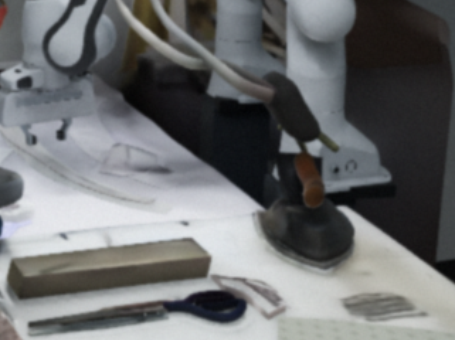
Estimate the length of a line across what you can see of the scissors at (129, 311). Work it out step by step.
Real size ≈ 25.3 cm
Endpoints: (52, 317), (246, 304)
Size in pixels = √((246 − 52)² + (317 − 304)²) = 194 px
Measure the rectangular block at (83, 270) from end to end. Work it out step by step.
Real size ≈ 28.2 cm
Endpoints: (7, 280), (211, 255)
Size in pixels = √((211 − 7)² + (280 − 255)²) = 206 px
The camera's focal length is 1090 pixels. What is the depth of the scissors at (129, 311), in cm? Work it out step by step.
Distance from the camera = focal length × real size / size in pixels = 1090 × 25.3 / 194 = 142.1 cm
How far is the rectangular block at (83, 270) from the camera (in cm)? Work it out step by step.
Distance from the camera = focal length × real size / size in pixels = 1090 × 28.2 / 206 = 149.2 cm
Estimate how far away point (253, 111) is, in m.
2.614
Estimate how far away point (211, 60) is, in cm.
162.9
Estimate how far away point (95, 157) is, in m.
2.193
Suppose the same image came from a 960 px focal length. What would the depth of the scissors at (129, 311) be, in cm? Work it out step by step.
Distance from the camera = focal length × real size / size in pixels = 960 × 25.3 / 194 = 125.2 cm
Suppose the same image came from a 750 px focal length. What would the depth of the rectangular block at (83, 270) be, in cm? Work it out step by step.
Distance from the camera = focal length × real size / size in pixels = 750 × 28.2 / 206 = 102.7 cm
